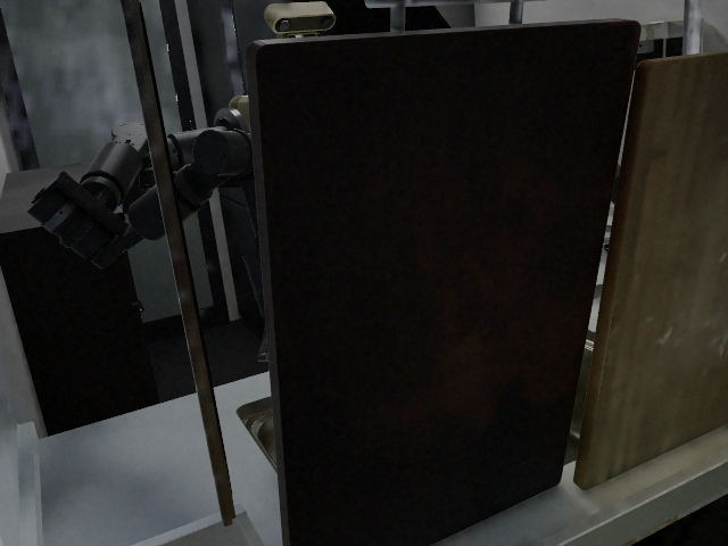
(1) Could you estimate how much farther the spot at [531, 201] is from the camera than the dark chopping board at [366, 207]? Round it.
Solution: 3 inches.
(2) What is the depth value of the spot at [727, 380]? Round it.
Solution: 31 inches.
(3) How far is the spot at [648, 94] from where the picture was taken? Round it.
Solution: 21 inches.
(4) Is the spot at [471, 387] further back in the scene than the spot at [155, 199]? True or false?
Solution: False.
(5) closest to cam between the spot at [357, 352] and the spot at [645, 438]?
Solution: The spot at [357, 352].
